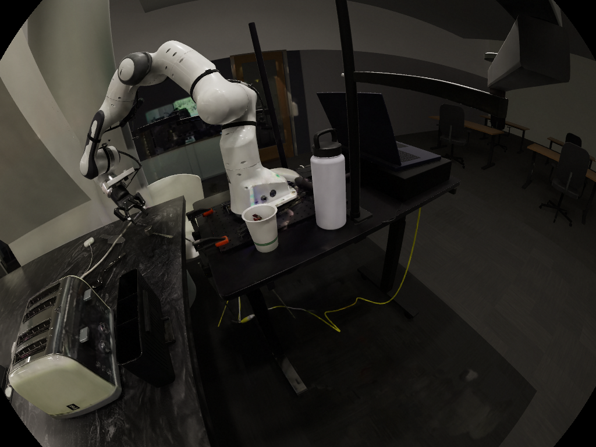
**Question:** Say the depth of the black cutlery holder seen at (136, 311).
**Answer:** 0.404 m

**Question:** Tell me whether the laptop stand seen at (392, 187) is closer to the camera than the paper cup seen at (265, 229).
**Answer:** no

**Question:** I'd like to know the distance between the black cutlery holder seen at (136, 311) and pixel (219, 250).
**Answer:** 0.300 m

**Question:** At what distance from the camera does the white drinking bottle seen at (326, 187) appear?
**Answer:** 0.595 m

